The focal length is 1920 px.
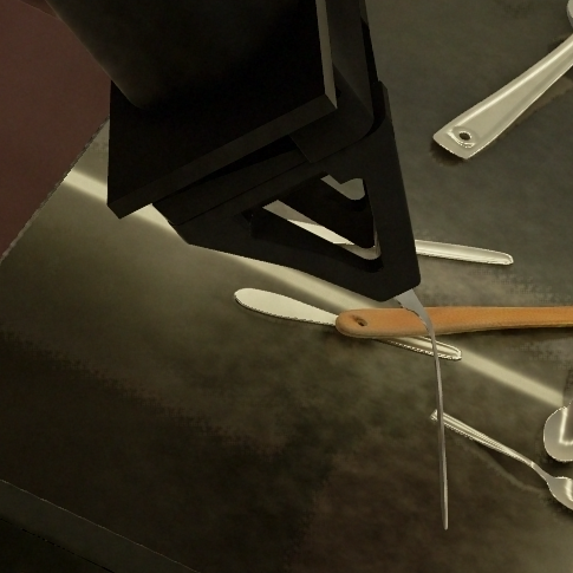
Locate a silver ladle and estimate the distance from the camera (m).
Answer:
(505, 104), 1.371 m

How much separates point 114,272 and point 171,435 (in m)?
0.127

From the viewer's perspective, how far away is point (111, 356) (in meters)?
1.081

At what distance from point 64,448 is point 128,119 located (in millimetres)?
530

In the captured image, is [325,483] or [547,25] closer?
[325,483]

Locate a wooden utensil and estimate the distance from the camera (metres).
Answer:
[529,317], 1.200 metres

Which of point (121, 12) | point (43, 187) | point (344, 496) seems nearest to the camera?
point (121, 12)

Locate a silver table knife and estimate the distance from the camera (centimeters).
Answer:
[274,305], 114.9 centimeters

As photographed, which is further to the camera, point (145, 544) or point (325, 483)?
point (325, 483)

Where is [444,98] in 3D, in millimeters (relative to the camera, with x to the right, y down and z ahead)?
(112, -133, 1364)

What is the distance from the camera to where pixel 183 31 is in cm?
48.4

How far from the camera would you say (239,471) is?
3.431 feet

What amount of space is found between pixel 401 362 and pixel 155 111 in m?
0.657

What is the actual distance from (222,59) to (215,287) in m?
0.660

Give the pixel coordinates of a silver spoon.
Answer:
[566, 425]

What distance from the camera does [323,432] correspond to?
3.565ft

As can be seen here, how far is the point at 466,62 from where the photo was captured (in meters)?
1.407

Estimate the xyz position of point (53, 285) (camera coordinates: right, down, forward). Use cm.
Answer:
(-13.5, -0.1, 110.8)

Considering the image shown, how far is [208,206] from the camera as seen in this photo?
515mm

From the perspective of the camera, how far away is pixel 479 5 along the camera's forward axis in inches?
57.83

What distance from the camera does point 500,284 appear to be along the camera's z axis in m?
1.231
